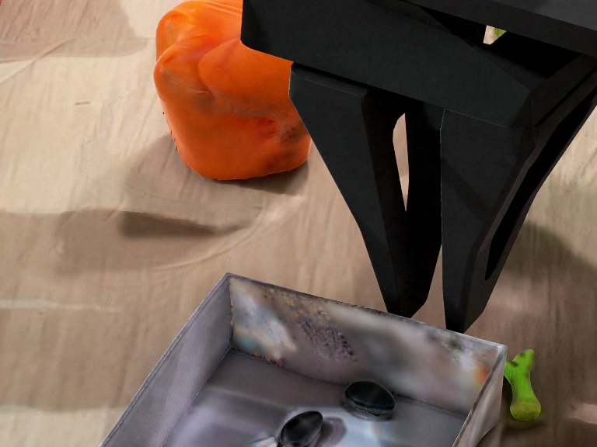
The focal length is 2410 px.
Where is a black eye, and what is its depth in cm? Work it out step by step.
Position in the image: (362, 400)
Edge pixels: (345, 387), (394, 406)
Apparent span = sqrt((394 - 345)**2 + (406 - 387)**2) = 53 px
Real span ~ 1.3 cm
Depth = focal length * real span / apparent span = 2410 * 1.3 / 53 = 59.1 cm
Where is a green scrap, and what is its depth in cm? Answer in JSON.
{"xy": [525, 407], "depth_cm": 57.0}
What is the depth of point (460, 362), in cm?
56.3
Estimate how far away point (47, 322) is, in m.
0.604
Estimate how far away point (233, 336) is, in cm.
58.9
